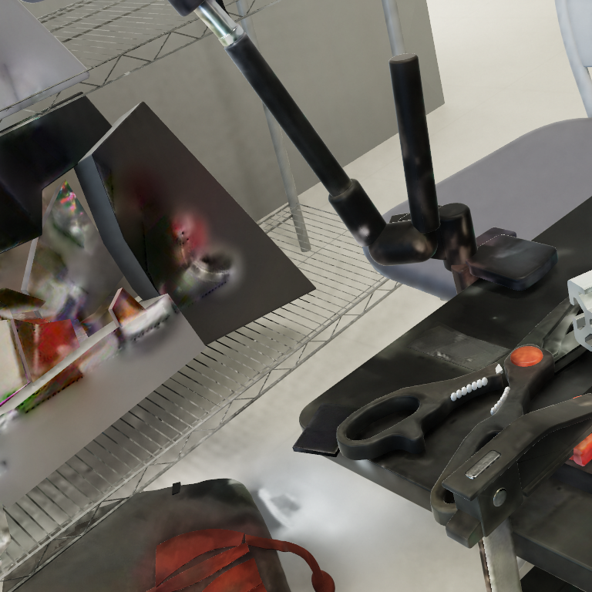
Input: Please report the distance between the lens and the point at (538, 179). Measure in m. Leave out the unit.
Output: 1.34
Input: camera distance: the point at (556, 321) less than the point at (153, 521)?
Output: Yes
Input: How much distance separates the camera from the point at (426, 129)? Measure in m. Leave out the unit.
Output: 0.61
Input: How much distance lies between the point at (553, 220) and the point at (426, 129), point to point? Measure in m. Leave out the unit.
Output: 0.66
